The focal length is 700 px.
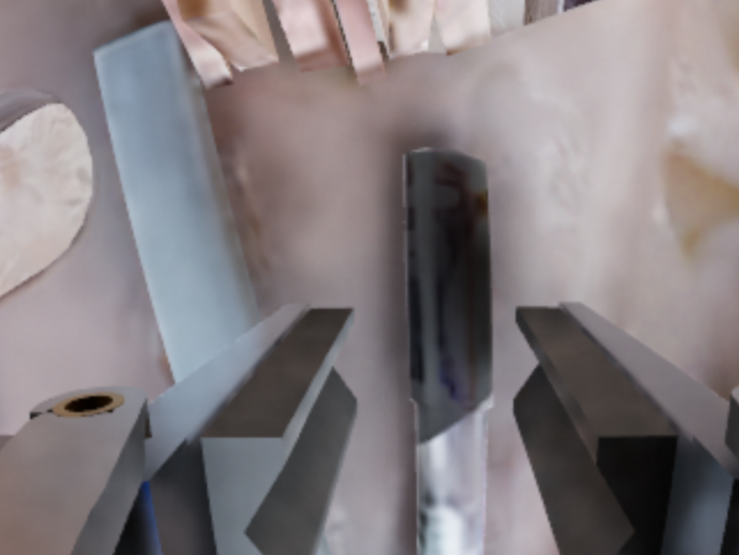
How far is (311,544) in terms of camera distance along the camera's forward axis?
0.071 metres

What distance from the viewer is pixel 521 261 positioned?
134mm

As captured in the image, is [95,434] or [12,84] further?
[12,84]

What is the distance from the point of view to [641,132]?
0.130 m

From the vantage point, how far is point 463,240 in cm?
12.3

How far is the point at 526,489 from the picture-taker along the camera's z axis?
0.446 feet

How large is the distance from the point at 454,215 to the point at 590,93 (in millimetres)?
39

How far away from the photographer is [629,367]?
0.247 feet

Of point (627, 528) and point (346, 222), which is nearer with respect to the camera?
point (627, 528)

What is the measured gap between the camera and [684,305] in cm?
13.1

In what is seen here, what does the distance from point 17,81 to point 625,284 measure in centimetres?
13.8

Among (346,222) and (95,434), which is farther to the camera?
(346,222)

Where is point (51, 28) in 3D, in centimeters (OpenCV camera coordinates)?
(-7.1, -5.8, 14.0)

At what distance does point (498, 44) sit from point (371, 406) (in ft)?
0.252

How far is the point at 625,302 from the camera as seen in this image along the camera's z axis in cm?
13.2

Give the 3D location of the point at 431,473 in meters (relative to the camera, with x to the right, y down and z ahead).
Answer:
(0.012, 0.037, 0.127)

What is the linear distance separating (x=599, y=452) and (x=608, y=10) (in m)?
0.105
